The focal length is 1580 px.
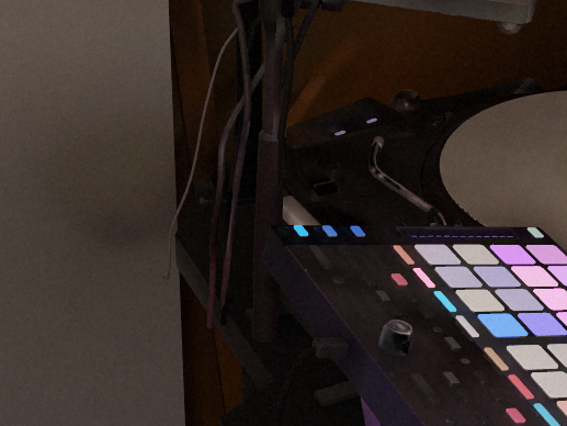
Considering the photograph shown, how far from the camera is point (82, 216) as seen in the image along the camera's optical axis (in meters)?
2.054

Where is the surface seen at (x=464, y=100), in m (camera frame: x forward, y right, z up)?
(1.763, 0.202, 0.126)

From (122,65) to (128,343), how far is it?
15.62 inches

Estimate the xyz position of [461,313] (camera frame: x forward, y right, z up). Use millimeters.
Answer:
(1062, 120, -68)

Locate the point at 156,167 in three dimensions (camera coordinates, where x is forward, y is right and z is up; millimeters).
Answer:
(2046, -165, 59)

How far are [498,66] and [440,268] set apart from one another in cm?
156.5

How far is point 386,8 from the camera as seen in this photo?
8.216 ft

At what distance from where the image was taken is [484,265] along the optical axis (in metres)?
1.134

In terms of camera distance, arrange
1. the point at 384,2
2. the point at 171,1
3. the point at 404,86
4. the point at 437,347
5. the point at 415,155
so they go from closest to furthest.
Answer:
the point at 437,347 → the point at 384,2 → the point at 415,155 → the point at 171,1 → the point at 404,86

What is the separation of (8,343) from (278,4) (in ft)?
3.409

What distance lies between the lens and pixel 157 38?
1.975m

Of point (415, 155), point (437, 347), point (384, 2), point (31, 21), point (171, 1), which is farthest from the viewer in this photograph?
point (171, 1)

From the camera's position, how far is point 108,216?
6.762ft

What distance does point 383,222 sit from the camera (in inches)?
53.76

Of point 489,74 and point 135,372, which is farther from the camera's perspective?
point 489,74

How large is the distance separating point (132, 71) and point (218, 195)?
2.299 ft

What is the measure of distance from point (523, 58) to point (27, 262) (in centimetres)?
98.7

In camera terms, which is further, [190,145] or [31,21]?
[190,145]

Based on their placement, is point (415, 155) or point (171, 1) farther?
point (171, 1)

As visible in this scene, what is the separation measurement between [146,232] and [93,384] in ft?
0.777

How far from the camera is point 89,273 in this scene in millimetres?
2089

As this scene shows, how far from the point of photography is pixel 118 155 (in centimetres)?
202.9

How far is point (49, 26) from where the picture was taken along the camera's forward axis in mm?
1941
